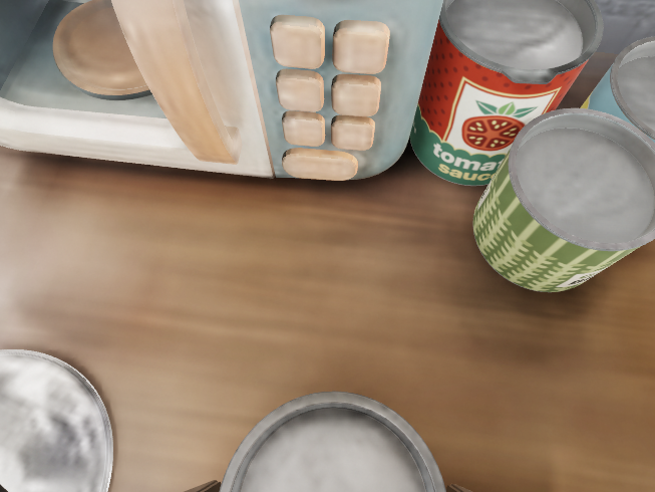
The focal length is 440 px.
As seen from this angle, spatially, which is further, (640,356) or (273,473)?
(640,356)

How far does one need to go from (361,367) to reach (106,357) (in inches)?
4.34

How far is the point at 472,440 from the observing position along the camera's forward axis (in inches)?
7.04

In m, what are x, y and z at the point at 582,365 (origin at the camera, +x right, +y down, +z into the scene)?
(0.111, 0.052, 0.189)

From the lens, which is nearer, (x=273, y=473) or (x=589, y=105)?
(x=273, y=473)

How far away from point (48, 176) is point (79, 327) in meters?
0.09

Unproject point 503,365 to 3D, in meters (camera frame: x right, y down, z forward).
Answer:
(0.076, 0.052, 0.190)

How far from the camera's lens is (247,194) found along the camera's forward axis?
226mm

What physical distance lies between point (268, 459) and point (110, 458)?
81mm

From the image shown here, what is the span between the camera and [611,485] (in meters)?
0.17

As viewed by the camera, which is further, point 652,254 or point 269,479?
point 652,254

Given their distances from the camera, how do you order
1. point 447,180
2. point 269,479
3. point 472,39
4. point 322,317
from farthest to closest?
point 447,180
point 322,317
point 472,39
point 269,479

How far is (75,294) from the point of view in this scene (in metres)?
0.21

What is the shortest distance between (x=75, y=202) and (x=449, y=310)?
19.0cm

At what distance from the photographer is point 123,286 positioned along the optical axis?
20.8 centimetres

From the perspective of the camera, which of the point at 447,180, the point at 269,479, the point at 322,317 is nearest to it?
the point at 269,479

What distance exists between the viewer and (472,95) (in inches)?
6.80

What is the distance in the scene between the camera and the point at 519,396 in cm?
18.5

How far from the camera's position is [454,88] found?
0.580 ft

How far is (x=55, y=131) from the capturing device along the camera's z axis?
0.707 feet

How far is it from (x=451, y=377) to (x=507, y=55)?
0.13m

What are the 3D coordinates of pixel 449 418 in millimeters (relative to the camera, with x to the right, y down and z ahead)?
(51, 71, 182)

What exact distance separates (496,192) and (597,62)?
0.472 feet
